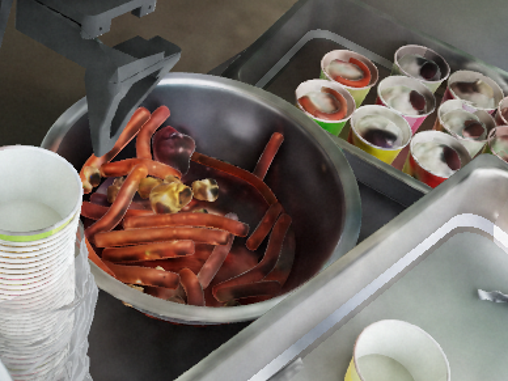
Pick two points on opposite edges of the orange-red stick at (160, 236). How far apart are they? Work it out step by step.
Actual size ~ 15.1 cm
Edges: (94, 237), (230, 235)
Apparent size = sqrt((230 - 94)**2 + (237 - 235)**2) = 136 px
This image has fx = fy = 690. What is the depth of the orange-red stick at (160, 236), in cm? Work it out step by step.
Distance from the camera = focal length * actual size / apparent size = 690 * 15.1 / 136 = 76.6 cm
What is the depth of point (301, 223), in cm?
88.0
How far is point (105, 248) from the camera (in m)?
0.813
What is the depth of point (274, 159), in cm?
91.6
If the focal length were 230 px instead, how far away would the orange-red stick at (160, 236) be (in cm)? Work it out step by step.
Distance from the camera = focal length * actual size / apparent size = 230 * 15.1 / 136 = 25.5 cm
